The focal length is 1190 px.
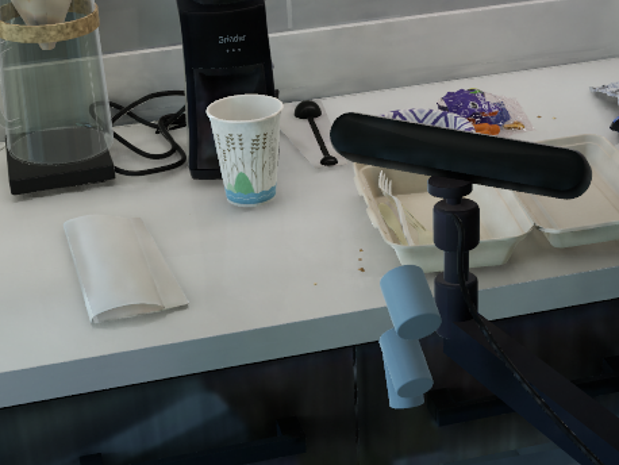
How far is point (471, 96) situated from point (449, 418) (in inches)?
19.53

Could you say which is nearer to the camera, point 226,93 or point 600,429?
point 600,429

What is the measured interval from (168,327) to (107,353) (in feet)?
0.23

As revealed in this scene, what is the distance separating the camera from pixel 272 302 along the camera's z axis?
47.43 inches

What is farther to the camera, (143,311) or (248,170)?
(248,170)

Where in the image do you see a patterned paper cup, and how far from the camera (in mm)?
[258, 138], 1358 mm

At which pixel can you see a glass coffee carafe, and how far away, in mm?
[35,45], 1407 mm

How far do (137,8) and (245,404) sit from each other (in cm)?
64.6

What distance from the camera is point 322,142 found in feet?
5.12

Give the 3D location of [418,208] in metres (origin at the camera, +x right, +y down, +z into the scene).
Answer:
(0.125, -0.027, 1.372)

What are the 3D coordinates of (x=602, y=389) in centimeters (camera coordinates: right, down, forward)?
(31.0, 16.7, 127.2)

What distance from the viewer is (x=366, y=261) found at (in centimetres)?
127.3

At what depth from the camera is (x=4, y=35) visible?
4.641 ft

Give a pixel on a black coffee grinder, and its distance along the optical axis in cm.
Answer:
(210, 35), 140.4 cm

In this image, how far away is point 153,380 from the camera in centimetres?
117.3

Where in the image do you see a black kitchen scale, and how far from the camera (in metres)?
(50, 176), 1.453 metres

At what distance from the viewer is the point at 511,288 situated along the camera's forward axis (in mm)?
1217

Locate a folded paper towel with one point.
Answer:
(112, 260)

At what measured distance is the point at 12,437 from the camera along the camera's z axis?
3.795ft

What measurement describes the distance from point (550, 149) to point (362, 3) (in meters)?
0.97

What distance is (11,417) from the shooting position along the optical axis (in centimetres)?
114.7
